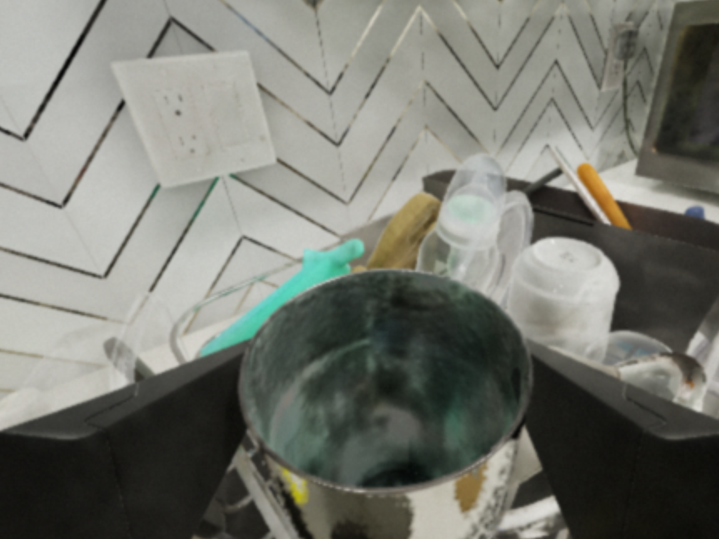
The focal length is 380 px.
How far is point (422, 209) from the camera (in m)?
0.316
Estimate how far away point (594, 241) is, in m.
0.319
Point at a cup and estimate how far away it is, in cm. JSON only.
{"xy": [429, 438], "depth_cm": 15.5}
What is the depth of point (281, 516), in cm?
20.0
